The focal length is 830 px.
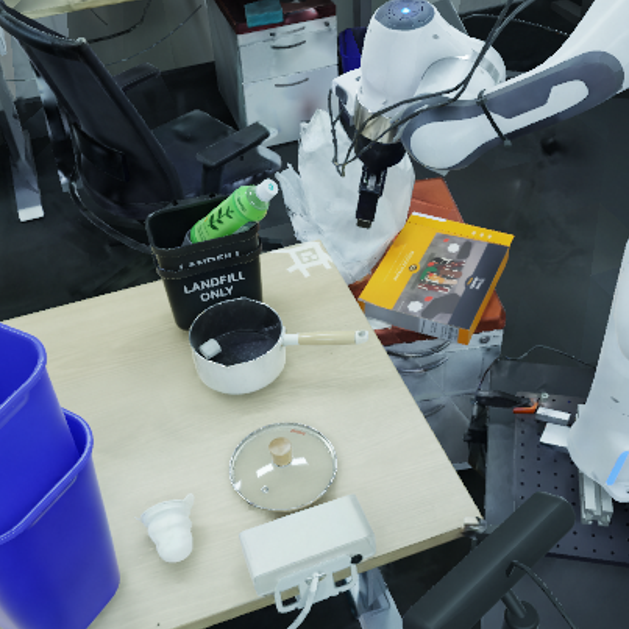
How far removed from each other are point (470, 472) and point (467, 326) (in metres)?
0.612

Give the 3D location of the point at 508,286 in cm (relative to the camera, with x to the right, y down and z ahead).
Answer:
(63.4, -9.3, 271.7)

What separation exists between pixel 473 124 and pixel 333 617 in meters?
1.362

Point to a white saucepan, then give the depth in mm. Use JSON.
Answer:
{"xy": [252, 347], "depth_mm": 1521}

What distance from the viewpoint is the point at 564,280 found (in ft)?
8.936

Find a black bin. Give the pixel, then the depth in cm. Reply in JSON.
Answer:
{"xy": [172, 220], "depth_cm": 151.1}

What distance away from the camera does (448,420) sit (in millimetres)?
2037

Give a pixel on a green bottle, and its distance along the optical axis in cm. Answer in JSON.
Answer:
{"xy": [228, 220], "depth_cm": 141.3}

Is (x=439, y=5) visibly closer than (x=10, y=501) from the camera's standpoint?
No

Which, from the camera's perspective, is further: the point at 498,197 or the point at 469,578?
the point at 498,197

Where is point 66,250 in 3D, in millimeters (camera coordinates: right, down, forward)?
(-890, -231, 2994)

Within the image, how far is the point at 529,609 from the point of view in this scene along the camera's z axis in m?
0.670

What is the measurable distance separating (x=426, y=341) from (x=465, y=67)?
94.0 cm

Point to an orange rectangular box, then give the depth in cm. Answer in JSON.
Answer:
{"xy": [439, 286], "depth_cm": 183.1}

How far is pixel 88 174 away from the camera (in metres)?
2.489

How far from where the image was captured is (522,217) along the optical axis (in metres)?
2.981

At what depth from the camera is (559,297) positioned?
2665 mm

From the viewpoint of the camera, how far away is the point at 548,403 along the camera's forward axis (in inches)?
55.30

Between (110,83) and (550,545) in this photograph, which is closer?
(550,545)

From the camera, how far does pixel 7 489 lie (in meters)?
0.905

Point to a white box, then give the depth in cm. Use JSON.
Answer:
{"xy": [298, 548], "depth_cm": 115.4}

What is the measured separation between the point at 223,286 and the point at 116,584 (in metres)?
0.548
